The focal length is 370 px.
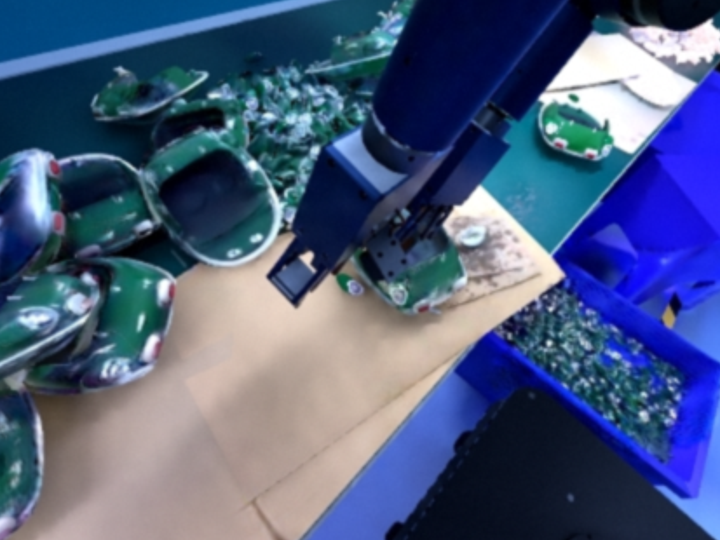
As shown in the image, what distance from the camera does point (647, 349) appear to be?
42.86 inches

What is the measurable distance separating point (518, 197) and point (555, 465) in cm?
52.7

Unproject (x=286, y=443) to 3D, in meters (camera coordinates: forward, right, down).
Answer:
(0.381, -0.073, 0.175)

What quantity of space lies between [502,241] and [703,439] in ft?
2.62

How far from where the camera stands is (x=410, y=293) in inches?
17.51

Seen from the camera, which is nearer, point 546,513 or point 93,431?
point 93,431

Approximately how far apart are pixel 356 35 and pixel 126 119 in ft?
1.37

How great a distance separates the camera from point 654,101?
0.89m

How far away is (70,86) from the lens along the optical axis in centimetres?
64.1

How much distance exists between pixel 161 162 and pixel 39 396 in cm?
27.6

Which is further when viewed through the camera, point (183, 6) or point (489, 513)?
point (183, 6)

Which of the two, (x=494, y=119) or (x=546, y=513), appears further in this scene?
(x=546, y=513)

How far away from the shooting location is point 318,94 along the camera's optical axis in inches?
24.02

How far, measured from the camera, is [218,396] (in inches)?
15.71

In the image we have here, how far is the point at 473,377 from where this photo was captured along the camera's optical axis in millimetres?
1150

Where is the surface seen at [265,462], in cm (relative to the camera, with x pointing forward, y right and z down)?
(37.0, -9.1, 18.8)

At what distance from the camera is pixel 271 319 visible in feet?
1.49
